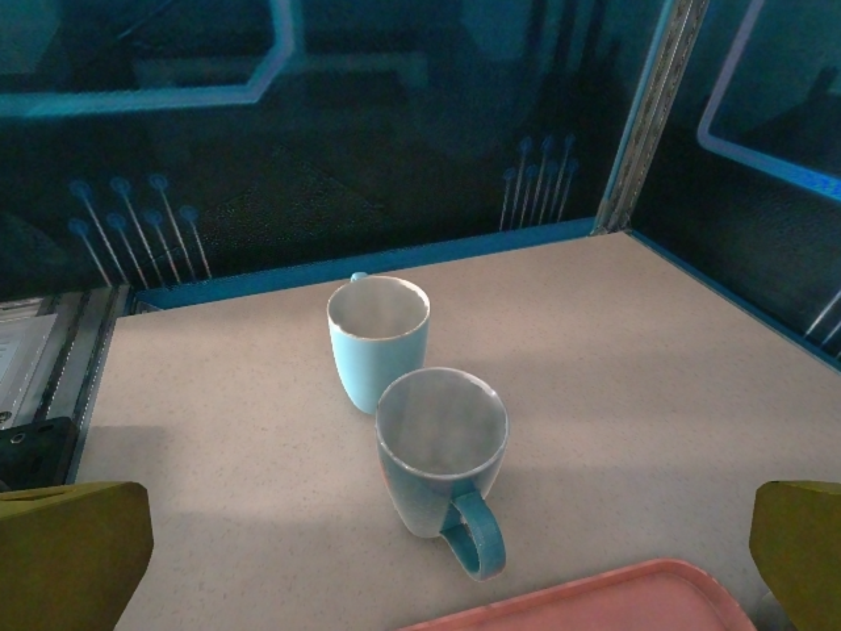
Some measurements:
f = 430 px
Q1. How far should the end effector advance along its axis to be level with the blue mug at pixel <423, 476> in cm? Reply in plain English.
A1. The forward offset of the blue mug at pixel <423, 476> from the gripper's fingertips along the gripper's axis is 14.8 centimeters.

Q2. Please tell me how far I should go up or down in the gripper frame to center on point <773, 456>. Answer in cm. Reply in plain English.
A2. The up/down offset of point <773, 456> from the tool axis, in the tool frame, is 13.7 centimeters down.

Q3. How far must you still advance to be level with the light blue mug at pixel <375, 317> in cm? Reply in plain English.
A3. Projected onto the approach axis, the distance from the fingertips to the light blue mug at pixel <375, 317> comes to 32.7 centimeters.

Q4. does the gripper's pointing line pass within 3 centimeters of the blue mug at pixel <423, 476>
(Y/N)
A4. N

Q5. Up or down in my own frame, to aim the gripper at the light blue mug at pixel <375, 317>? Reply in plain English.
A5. In gripper coordinates, pointing straight at the light blue mug at pixel <375, 317> requires the gripper to move down.

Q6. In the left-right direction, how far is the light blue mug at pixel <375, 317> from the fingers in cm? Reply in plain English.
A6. Measured sideways from the fingers, the position of the light blue mug at pixel <375, 317> is 4.6 centimeters left.

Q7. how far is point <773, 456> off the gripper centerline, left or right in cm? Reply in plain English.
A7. The horizontal offset in the image from the tool tip to point <773, 456> is 29.7 centimeters right.

